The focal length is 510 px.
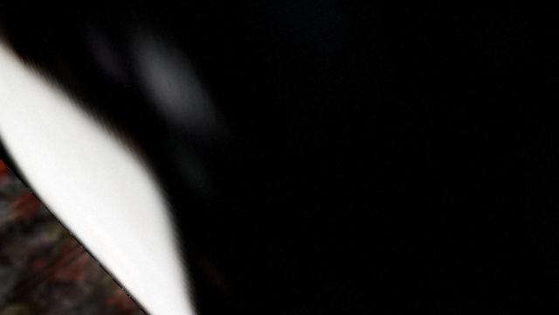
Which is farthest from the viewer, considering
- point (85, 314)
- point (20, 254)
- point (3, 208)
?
point (3, 208)

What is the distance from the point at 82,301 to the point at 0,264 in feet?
1.08

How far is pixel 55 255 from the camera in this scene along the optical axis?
1.69 metres

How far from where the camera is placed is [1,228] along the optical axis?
5.789ft

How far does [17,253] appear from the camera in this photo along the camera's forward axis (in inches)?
66.75

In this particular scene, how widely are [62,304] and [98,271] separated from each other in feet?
0.47

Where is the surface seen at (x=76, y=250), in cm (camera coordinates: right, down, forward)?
(-68.0, 31.1, 170.3)

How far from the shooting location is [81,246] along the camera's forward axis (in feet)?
5.63

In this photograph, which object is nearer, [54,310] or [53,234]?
[54,310]

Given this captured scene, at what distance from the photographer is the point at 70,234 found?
5.732 ft

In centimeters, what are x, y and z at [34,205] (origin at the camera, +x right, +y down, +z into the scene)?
(-88.4, 17.2, 183.7)

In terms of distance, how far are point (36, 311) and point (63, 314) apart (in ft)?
0.28

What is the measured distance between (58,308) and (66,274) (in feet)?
0.39

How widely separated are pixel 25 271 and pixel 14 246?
0.12 m

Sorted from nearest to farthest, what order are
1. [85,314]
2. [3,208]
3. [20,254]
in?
[85,314], [20,254], [3,208]

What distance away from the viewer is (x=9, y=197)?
6.109ft

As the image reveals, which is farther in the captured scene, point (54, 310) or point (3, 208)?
point (3, 208)

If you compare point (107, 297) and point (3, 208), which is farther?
point (3, 208)

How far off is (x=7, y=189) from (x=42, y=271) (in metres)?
0.42

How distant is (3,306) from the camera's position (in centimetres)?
156.2

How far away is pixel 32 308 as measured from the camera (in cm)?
155.8

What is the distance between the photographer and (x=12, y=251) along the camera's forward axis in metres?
1.70

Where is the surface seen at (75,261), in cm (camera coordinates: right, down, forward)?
(-67.1, 34.1, 167.5)
